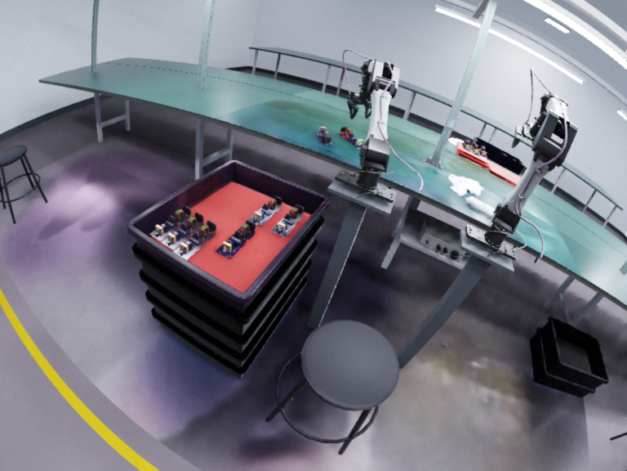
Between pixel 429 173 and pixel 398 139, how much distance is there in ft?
1.387

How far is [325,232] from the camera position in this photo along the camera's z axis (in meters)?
2.004

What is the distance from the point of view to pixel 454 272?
77.44 inches

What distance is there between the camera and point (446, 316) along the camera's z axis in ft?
3.335

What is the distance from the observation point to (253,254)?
37.74 inches

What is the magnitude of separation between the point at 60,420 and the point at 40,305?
64.6 cm

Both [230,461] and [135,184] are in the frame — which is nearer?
[230,461]

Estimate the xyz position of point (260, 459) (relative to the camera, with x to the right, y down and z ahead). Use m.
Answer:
(-0.199, 0.832, 0.862)

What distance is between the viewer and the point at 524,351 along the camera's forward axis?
148.5 cm

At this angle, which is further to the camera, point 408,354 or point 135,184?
point 135,184

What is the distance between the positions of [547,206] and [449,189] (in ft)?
3.235

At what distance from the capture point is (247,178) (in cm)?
127.6

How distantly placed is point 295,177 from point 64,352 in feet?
7.006

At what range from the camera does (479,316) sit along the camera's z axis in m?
1.672

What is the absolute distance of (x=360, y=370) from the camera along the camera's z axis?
0.786m

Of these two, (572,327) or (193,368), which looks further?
(572,327)

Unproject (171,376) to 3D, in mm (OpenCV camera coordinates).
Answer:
(-591, 588, 1030)
